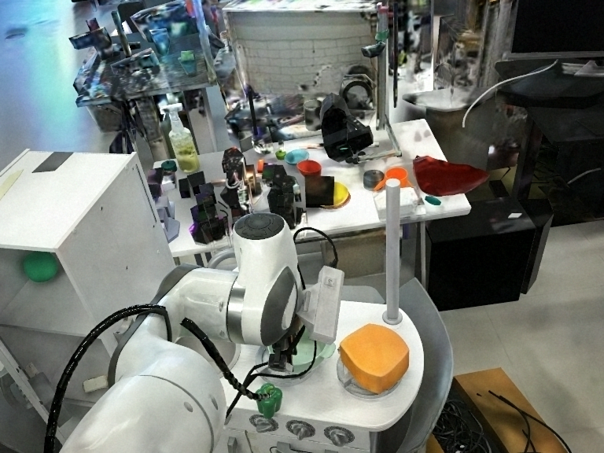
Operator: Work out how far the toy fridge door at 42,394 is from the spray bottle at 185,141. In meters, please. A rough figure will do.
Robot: Around 1.2 m, point to point.
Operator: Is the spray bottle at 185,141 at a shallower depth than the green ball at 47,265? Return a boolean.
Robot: false
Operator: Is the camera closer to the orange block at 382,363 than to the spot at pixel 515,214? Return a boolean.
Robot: true
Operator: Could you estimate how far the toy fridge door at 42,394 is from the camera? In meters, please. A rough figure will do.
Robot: Somewhere near 1.1 m.
